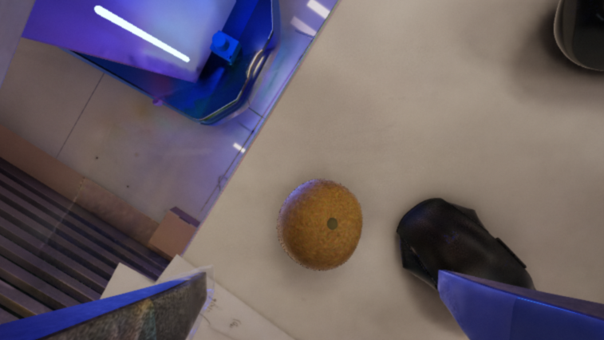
Between the surface at [543, 61] and the brown kiwi at pixel [326, 226], the one lying at greater depth is the surface at [543, 61].
Between the surface at [345, 53] and the surface at [160, 180], the one lying at greater depth is the surface at [160, 180].
In the real scene, the surface at [543, 61] and the brown kiwi at pixel [326, 226] are separated by 21.0 cm, point to point.
distance from the surface at [485, 49] to the surface at [571, 290] is roughly 21.3 cm
Measured from the camera, the surface at [485, 49] is 17.4 cm away.
